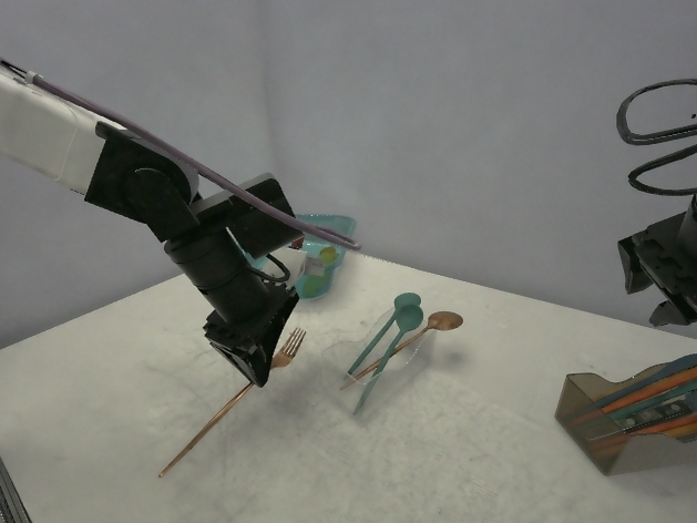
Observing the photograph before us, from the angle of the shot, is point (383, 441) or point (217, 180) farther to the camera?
point (383, 441)

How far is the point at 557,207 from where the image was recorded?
0.581m

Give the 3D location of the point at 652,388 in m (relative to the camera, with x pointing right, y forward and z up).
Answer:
(0.358, 0.369, -0.150)

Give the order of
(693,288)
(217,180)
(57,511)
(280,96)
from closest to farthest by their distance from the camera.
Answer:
1. (217,180)
2. (693,288)
3. (57,511)
4. (280,96)

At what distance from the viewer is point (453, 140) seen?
2.122ft

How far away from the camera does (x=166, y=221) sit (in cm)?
25.0

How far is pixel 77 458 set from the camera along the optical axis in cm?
35.2

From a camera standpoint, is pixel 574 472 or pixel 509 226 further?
pixel 509 226

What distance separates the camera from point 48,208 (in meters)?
0.559

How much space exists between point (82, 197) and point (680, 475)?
3.153 ft

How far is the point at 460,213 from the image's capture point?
0.692 m

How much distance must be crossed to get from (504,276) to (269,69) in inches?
31.44

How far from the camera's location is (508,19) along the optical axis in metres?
0.527

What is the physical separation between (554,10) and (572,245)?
0.389 meters

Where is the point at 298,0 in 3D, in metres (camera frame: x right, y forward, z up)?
(-0.116, 0.729, 0.610)

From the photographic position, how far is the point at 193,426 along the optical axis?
387mm

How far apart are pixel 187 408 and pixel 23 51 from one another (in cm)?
61.3
